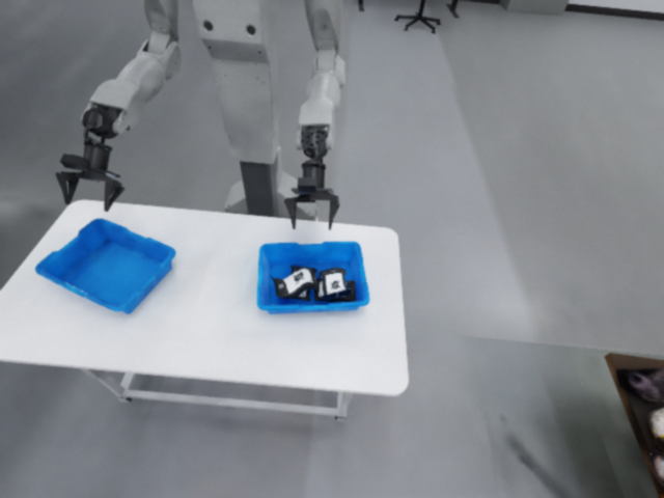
(1) Is the black white packet at (302, 283) in excess of 200 cm from the lens?
Solution: No.
(2) Is the spot at (261, 142) nearer to the camera than the blue bin at (88, 264), or the other way round?
Solution: blue bin at (88, 264)
(3) Quick one: depth of the spot at (237, 65) in cm?
Solution: 112.6
(4) Need depth of the spot at (99, 114) from the camera. I need it in cm.
Solution: 88.3
(5) Please report the distance between the lens and the spot at (325, 97). I need it in cm.
Solution: 99.8
(6) Taking depth into account, what's the distance between the black white packet at (302, 283) and the blue bin at (88, 264) in cm?
Solution: 68.6
(7) I want to know how far the spot at (311, 5) is from the spot at (237, 65). I need it in cm.
Solution: 28.9
